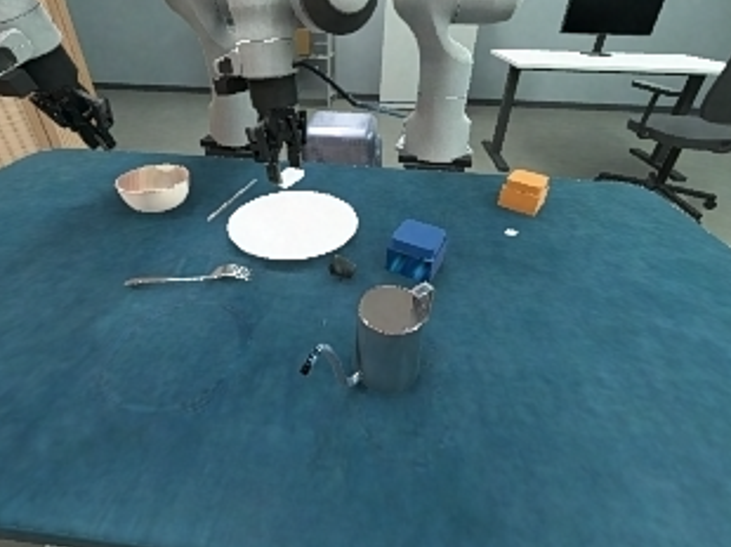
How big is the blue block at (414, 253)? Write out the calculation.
Actual span ~ 8.0 cm
Edge pixels: (407, 277), (425, 224)
Span in pixels = sqrt((425 - 407)**2 + (277 - 224)**2) = 56 px
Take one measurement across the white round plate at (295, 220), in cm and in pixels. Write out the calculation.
Actual span ~ 20.4 cm
Edge pixels: (228, 225), (355, 225)
Span in pixels = 355 - 228 = 127 px
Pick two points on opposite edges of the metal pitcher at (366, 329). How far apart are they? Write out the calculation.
Actual span ~ 9.2 cm
Edge pixels: (357, 381), (375, 288)
Span in pixels = sqrt((375 - 357)**2 + (381 - 288)**2) = 95 px
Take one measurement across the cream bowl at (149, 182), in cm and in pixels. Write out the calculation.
Actual span ~ 12.5 cm
Edge pixels: (118, 188), (188, 188)
Span in pixels = 188 - 118 = 70 px
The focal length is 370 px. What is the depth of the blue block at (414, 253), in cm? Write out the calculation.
Depth = focal length * actual span / span in pixels = 370 * 8.0 / 56 = 52.9 cm
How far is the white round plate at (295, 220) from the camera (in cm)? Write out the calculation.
Depth = focal length * actual span / span in pixels = 370 * 20.4 / 127 = 59.4 cm
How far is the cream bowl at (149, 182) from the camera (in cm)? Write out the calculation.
Depth = focal length * actual span / span in pixels = 370 * 12.5 / 70 = 66.1 cm
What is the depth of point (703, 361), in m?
0.399
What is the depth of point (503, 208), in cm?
68.5
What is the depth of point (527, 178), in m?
0.673
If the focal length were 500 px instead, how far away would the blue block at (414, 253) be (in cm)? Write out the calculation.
Depth = focal length * actual span / span in pixels = 500 * 8.0 / 56 = 71.4 cm
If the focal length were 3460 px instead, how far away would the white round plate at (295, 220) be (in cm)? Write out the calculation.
Depth = focal length * actual span / span in pixels = 3460 * 20.4 / 127 = 555.8 cm
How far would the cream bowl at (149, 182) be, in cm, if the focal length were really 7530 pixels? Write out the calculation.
Depth = focal length * actual span / span in pixels = 7530 * 12.5 / 70 = 1344.6 cm
